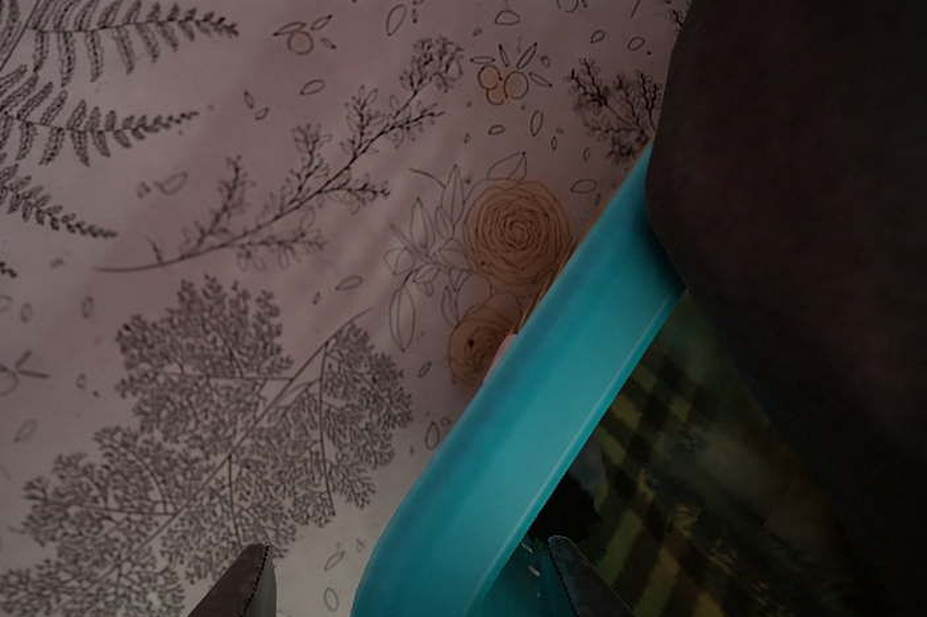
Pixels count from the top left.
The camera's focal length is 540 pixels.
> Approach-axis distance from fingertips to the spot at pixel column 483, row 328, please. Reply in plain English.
3.6 inches in the pointing direction.
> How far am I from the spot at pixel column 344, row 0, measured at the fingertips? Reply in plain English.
I estimate 6.5 inches.
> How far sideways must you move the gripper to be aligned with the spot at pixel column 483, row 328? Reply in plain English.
Estimate: 1.0 inches right.
